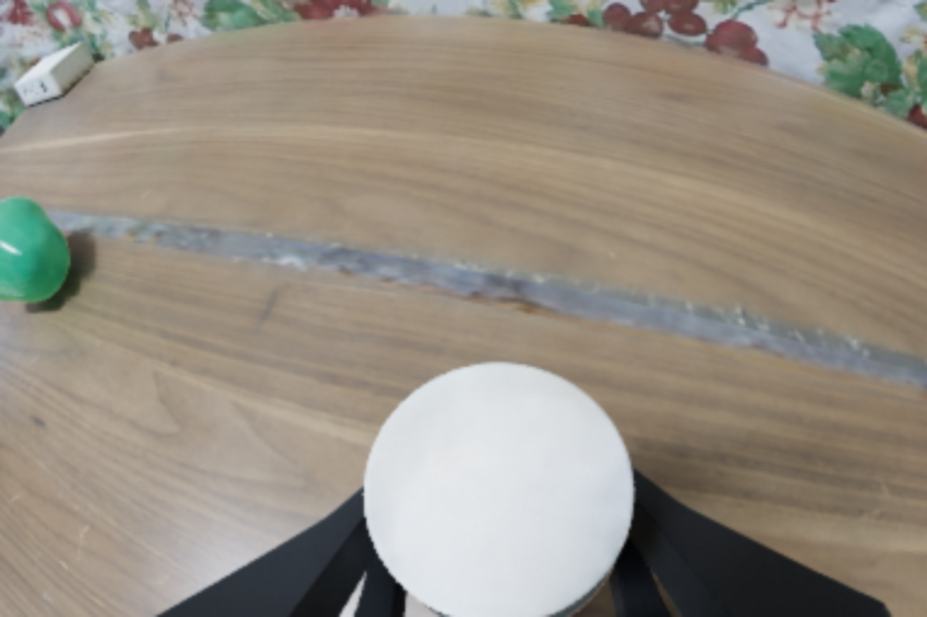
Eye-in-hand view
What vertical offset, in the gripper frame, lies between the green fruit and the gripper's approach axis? 54mm up
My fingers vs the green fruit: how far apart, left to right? 288mm left
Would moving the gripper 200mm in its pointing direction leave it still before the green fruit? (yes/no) No
